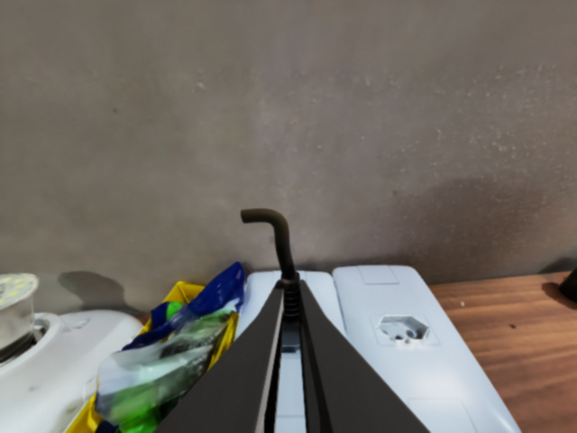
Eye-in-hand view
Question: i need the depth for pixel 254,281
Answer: roughly 17.0 centimetres

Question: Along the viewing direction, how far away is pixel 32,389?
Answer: roughly 11.4 centimetres

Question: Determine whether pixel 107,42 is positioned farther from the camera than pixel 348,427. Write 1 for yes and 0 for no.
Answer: 1

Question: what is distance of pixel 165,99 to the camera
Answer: roughly 9.5 centimetres

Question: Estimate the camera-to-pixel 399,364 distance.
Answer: roughly 12.0 centimetres

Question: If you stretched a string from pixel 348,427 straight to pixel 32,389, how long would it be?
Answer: roughly 19.5 centimetres

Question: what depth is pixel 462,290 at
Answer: roughly 22.3 centimetres

